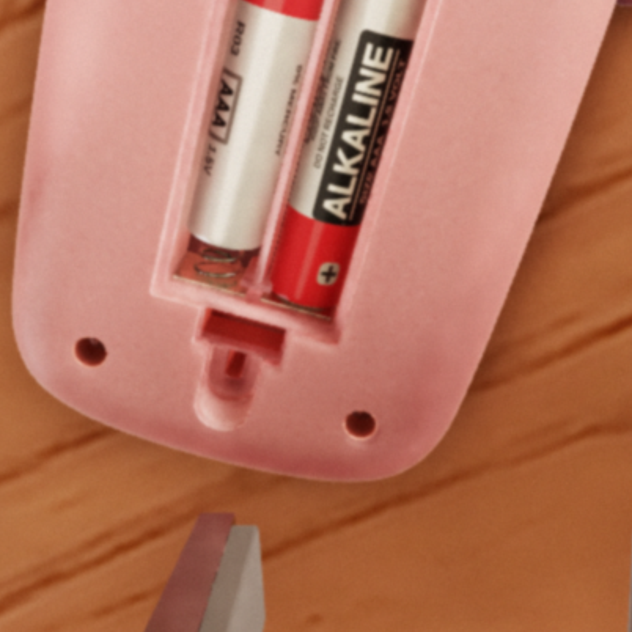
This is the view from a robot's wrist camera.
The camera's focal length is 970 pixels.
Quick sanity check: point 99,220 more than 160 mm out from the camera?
no
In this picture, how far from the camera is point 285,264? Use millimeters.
129 mm
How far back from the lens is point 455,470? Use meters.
0.163 m
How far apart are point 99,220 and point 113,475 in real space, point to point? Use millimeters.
60 mm
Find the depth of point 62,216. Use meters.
0.126 m
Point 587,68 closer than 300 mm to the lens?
yes
